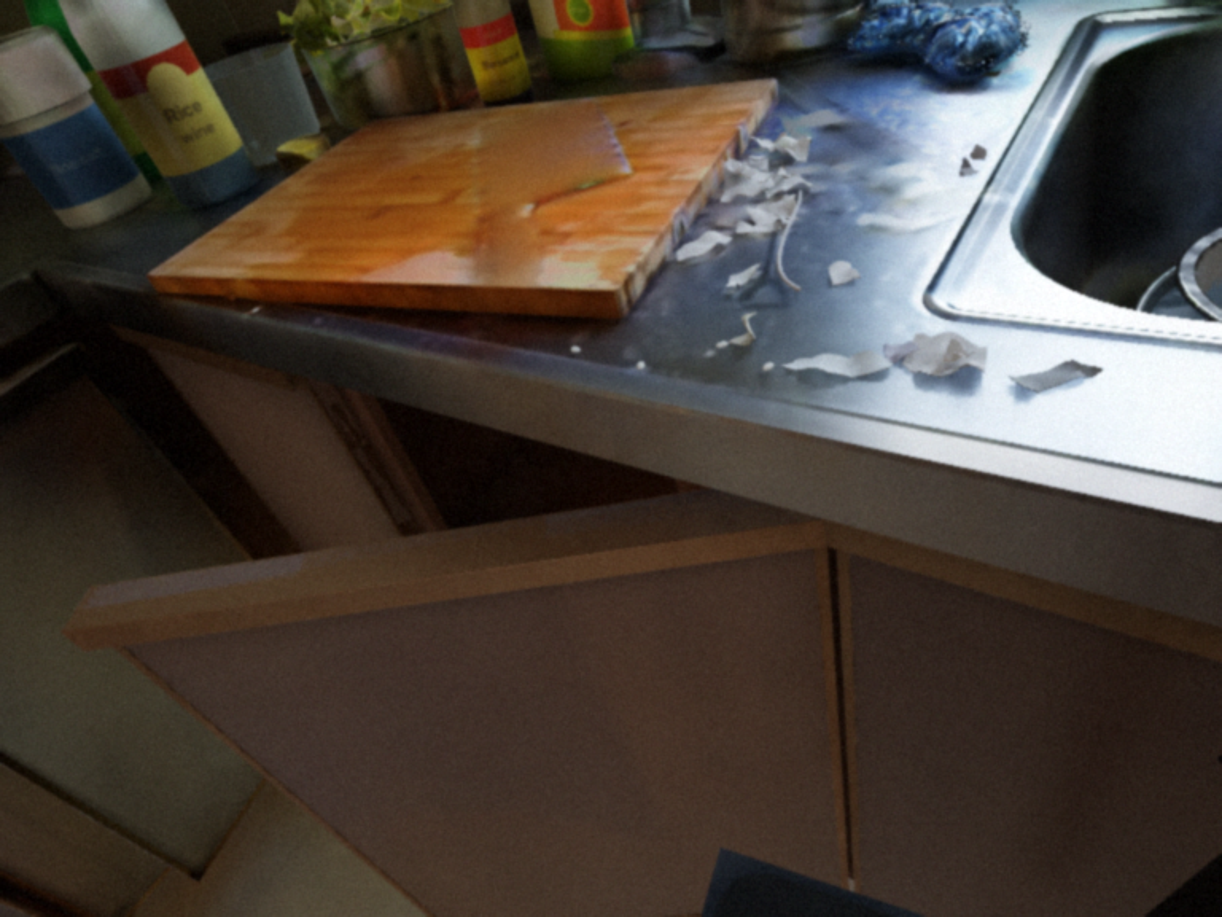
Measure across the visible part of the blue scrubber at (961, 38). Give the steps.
True size ≈ 13.5 cm
Edges: (849, 38), (1029, 38)
Size in pixels = 1029 - 849 = 180 px
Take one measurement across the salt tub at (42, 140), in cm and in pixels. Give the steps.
True size ≈ 8.7 cm
Edges: (11, 155), (97, 105)
Size in pixels = sqrt((97 - 11)^2 + (155 - 105)^2) = 99 px
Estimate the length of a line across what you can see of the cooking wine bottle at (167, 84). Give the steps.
True size ≈ 7.6 cm
Edges: (122, 112), (200, 65)
Size in pixels = sqrt((200 - 122)^2 + (112 - 65)^2) = 91 px
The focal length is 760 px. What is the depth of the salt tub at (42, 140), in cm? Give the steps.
Distance = focal length * true size / size in pixels = 760 * 8.7 / 99 = 66.8 cm
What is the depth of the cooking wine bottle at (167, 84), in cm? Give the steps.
Distance = focal length * true size / size in pixels = 760 * 7.6 / 91 = 63.5 cm
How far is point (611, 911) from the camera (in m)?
0.759
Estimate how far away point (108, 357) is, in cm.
77.5
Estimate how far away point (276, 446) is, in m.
0.754
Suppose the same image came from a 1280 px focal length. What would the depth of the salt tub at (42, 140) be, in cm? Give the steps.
Distance = focal length * true size / size in pixels = 1280 * 8.7 / 99 = 112.5 cm
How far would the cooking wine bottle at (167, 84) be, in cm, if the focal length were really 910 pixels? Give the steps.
Distance = focal length * true size / size in pixels = 910 * 7.6 / 91 = 76.0 cm
